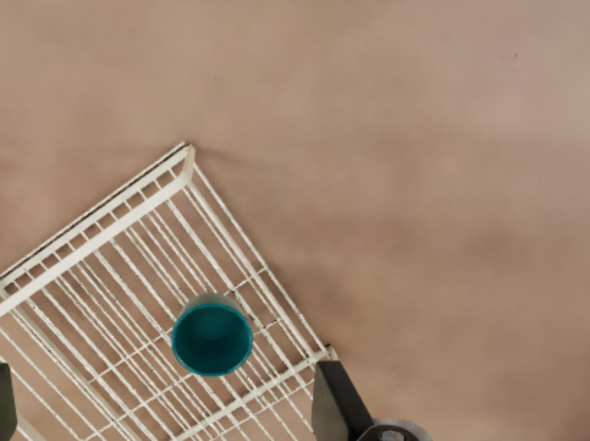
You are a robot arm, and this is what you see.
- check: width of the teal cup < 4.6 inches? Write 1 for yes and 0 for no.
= 1
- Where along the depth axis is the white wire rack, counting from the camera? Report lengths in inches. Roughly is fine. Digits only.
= 16
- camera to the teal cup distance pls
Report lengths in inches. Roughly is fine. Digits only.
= 18
